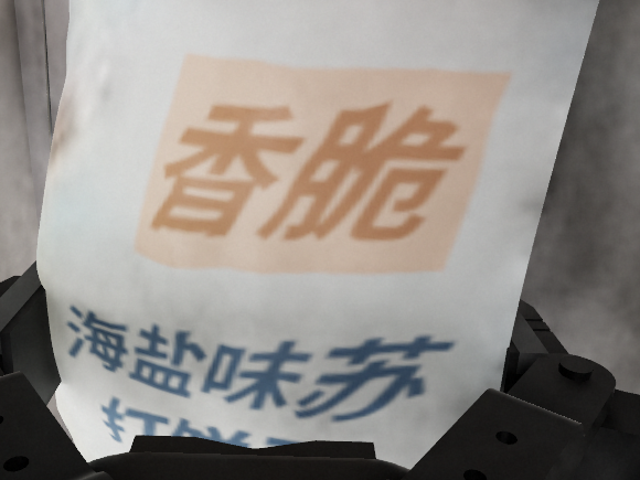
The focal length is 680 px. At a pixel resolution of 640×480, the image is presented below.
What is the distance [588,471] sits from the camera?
10.4 centimetres

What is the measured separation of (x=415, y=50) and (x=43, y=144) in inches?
4.56

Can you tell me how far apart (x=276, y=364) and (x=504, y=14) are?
65 millimetres

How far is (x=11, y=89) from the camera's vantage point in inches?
6.67

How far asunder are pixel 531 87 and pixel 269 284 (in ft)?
0.17

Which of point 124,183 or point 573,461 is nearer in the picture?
point 573,461

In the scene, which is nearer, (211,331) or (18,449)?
(18,449)

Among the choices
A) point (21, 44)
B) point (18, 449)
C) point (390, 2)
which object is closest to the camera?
point (18, 449)

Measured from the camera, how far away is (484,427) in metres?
0.08

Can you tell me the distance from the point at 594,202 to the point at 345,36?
73 mm

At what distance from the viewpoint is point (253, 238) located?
0.11 metres

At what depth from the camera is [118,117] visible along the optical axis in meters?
0.11

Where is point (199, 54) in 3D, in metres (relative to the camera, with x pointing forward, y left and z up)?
(0.108, 0.019, 0.030)

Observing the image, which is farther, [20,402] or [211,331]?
[211,331]

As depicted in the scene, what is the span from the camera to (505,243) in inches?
4.23

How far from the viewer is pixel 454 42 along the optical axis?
10.0cm

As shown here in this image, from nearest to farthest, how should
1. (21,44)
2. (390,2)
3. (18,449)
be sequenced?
(18,449) → (390,2) → (21,44)

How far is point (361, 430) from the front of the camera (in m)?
0.12

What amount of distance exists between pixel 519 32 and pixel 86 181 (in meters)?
0.07

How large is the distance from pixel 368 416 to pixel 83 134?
0.227ft

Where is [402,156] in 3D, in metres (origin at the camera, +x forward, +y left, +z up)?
(0.104, -0.013, 0.013)

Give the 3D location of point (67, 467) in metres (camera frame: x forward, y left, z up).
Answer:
(0.071, 0.026, -0.024)

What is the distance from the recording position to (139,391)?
12.2 cm
